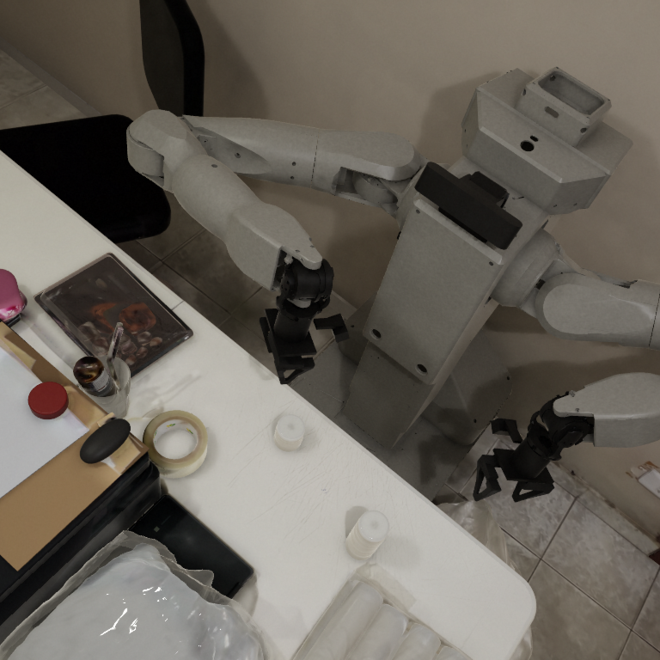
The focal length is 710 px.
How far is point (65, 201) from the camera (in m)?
1.909
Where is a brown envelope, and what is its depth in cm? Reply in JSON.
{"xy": [67, 481], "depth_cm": 107.7}
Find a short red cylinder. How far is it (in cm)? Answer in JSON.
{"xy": [54, 394], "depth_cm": 112.2}
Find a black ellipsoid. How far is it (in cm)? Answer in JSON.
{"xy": [102, 443], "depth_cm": 109.1}
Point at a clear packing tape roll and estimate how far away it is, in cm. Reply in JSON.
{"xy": [195, 456], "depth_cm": 125.2}
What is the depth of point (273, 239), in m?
1.086
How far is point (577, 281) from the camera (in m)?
1.218
